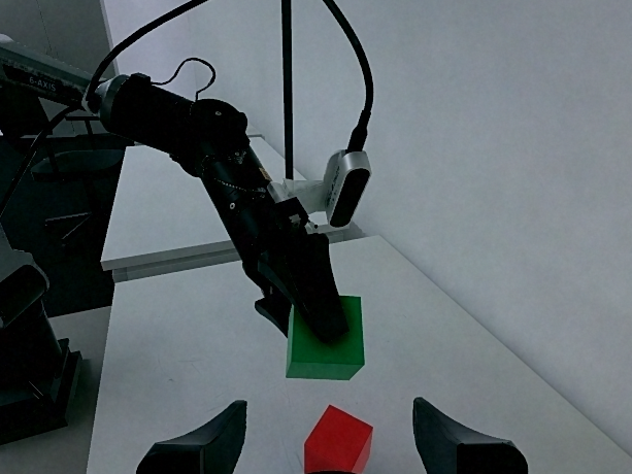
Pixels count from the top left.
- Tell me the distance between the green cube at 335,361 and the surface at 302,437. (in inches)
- 10.8in
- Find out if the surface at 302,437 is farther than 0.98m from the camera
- No
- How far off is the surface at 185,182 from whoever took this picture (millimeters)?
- 1235mm
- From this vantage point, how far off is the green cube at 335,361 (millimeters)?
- 249mm
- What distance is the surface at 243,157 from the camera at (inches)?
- 12.7in
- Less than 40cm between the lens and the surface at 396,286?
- No
